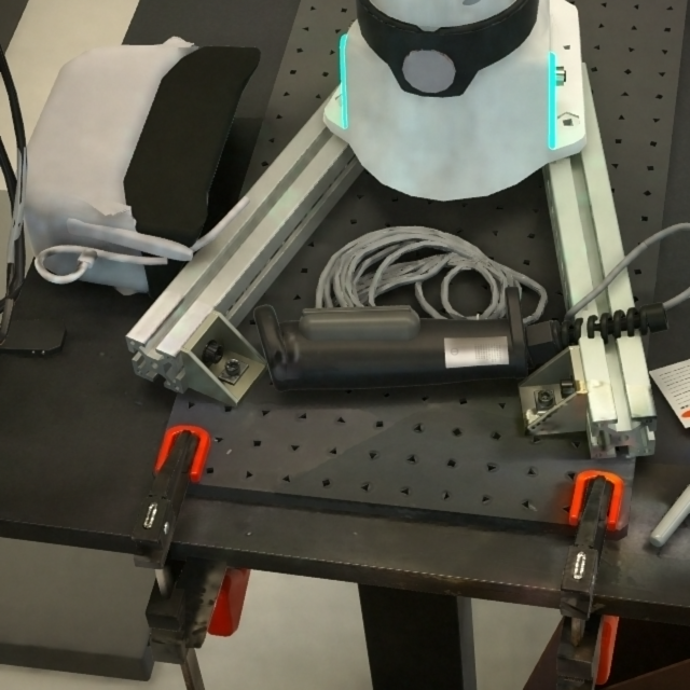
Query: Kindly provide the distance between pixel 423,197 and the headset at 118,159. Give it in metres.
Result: 0.22 meters
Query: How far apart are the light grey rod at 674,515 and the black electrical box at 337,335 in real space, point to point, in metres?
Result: 0.24 meters
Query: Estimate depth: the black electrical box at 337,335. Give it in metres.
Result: 1.21 meters
